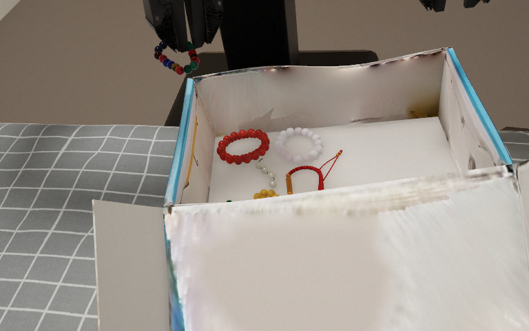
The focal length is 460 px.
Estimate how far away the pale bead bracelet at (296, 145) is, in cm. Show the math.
True size ~ 7.0 cm
Opposite edges: (275, 145), (323, 145)
Size in the image = 323 - 275 = 48 px
Distance from the camera = focal length * true size / size in the image = 460 * 7.0 / 48 = 67.1 cm
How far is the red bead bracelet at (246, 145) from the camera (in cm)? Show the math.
True size ~ 8.0 cm
Opposite edges: (217, 153), (269, 140)
Size in the image = sqrt((269 - 217)**2 + (153 - 140)**2) = 54 px
Distance from the camera = focal length * true size / size in the image = 460 * 8.0 / 54 = 68.1 cm
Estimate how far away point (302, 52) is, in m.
1.38
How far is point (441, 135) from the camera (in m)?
0.66
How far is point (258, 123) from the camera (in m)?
0.71
